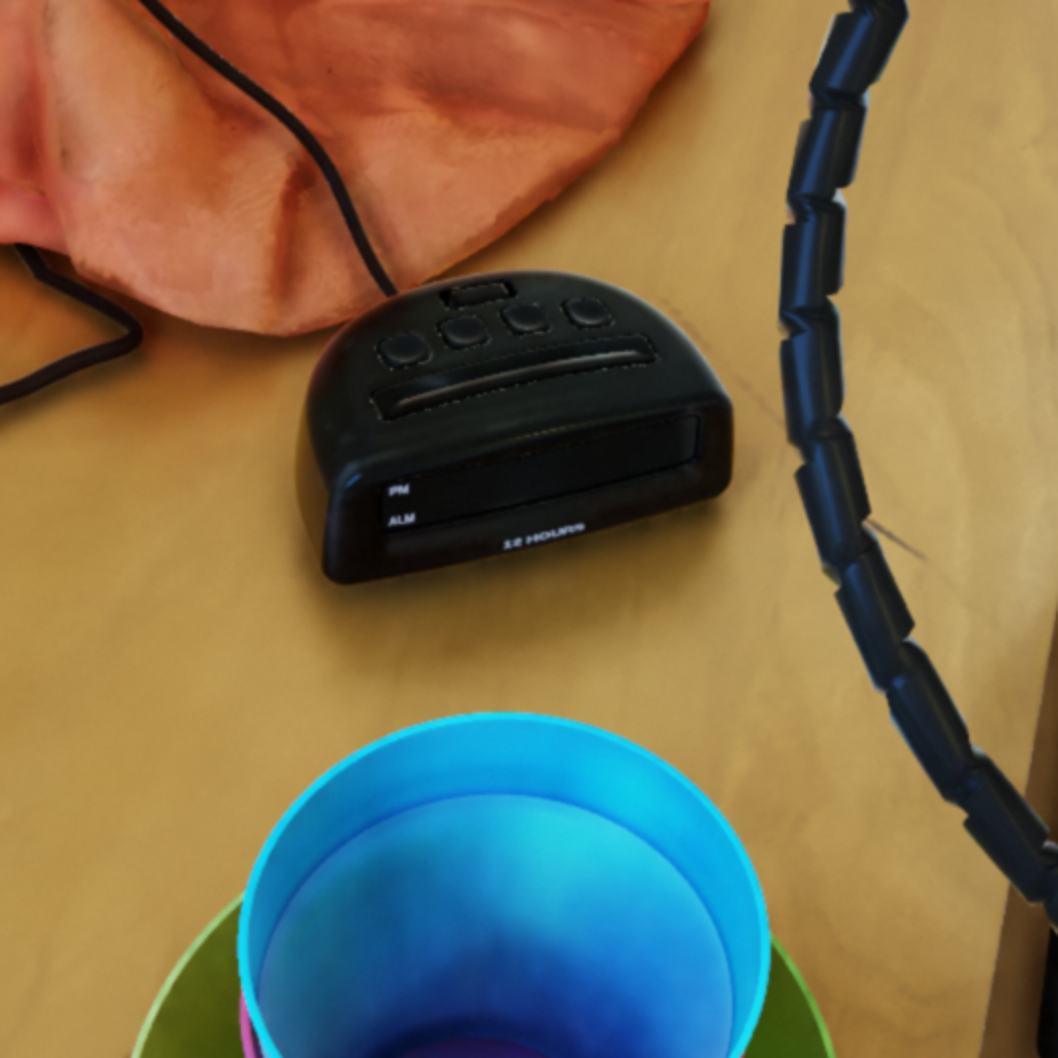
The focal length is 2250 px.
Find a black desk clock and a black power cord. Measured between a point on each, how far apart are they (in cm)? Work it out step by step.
Black desk clock: at (526, 395), depth ≈ 51.3 cm
Black power cord: at (377, 272), depth ≈ 58.0 cm
Offset across the image ≈ 5.8 cm
Depth offset = 58.0 - 51.3 = 6.7 cm
Total distance = √(offset across the image² + depth offset²) = √(5.8² + 6.7²) = 8.9 cm
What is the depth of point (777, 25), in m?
0.704
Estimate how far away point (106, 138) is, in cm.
54.1
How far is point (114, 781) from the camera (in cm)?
47.5
